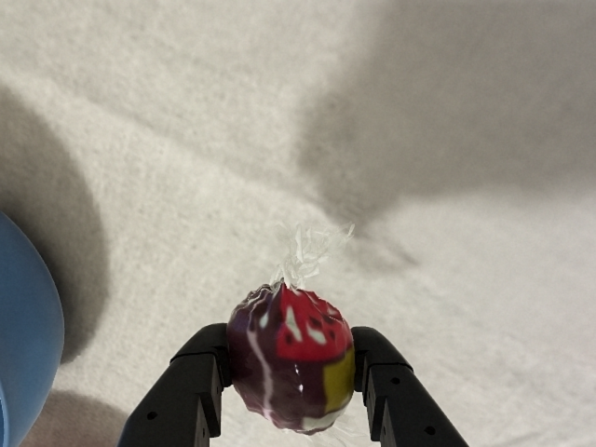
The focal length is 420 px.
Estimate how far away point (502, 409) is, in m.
0.134
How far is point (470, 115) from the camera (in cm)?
10.7
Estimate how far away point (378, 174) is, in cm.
11.8
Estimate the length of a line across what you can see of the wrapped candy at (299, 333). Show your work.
Actual size ≈ 2.4 cm
Edge pixels: (228, 341), (350, 329)
Size in pixels = √((350 - 228)² + (341 - 329)²) = 123 px
